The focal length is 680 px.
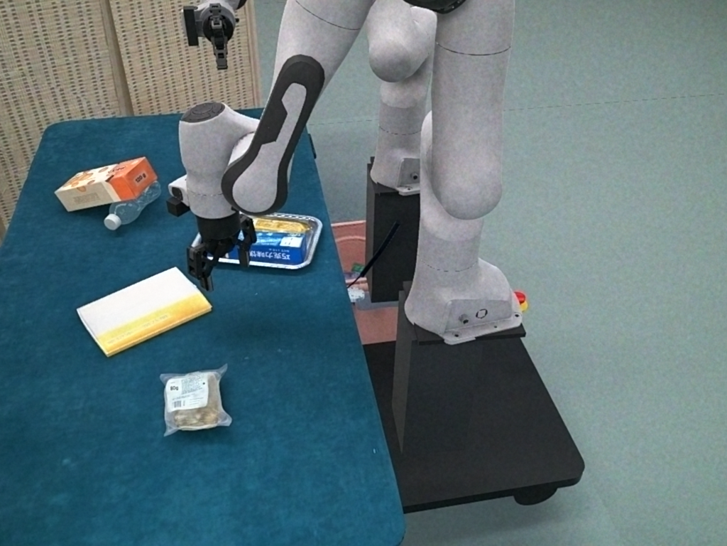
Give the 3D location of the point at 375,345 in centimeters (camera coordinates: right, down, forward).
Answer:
(3.8, 22.1, 209.4)

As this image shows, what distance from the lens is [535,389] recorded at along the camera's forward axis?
1.97 metres

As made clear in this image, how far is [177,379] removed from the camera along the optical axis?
112.4 centimetres

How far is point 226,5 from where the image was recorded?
169.3 centimetres

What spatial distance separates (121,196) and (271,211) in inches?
22.86

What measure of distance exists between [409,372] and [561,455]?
700mm

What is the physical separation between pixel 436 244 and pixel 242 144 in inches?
14.30

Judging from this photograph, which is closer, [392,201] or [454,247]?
[454,247]

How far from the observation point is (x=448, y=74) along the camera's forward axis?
3.204 feet

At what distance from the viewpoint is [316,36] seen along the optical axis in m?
0.93

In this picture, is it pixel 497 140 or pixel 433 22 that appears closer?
pixel 497 140

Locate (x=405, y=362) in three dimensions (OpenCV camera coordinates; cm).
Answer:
(8.3, 17.9, 136.1)

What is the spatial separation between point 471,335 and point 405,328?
0.14 meters

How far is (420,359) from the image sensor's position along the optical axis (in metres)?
1.30

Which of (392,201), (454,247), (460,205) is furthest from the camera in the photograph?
(392,201)

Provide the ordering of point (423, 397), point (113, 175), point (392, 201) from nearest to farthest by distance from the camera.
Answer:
point (423, 397), point (113, 175), point (392, 201)

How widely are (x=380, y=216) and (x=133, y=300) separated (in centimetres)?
64.3

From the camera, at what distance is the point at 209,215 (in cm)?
113.1

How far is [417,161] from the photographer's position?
5.291ft

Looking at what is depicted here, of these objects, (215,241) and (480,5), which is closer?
(480,5)

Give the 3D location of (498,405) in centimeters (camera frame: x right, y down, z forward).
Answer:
(37.8, 37.2, 191.9)

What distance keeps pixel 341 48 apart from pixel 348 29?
0.091 ft

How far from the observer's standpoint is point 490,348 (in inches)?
82.37
